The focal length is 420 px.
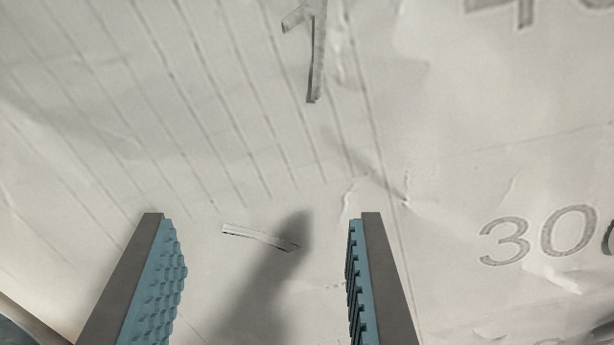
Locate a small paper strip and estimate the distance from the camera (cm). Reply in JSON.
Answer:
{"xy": [261, 235], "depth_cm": 15.3}

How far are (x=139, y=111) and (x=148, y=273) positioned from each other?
5.1 centimetres

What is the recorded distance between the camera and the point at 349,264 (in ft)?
0.342

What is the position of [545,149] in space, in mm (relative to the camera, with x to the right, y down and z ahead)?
(76, -7, 132)

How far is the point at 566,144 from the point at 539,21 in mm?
44

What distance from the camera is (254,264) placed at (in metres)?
0.166

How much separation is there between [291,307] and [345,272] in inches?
3.22

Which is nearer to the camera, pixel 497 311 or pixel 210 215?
pixel 210 215

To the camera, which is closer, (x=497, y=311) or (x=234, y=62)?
(x=234, y=62)

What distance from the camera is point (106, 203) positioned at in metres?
0.137

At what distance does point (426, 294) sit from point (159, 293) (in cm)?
12.6

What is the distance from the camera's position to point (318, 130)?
0.128 metres

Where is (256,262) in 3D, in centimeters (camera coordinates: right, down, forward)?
(-2.0, 3.6, 16.5)

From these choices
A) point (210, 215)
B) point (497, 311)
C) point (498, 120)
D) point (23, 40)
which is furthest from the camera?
point (497, 311)

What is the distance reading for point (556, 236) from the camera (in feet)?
0.520

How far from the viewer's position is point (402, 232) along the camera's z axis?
157 millimetres

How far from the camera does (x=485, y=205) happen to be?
148 millimetres

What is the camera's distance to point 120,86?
115mm
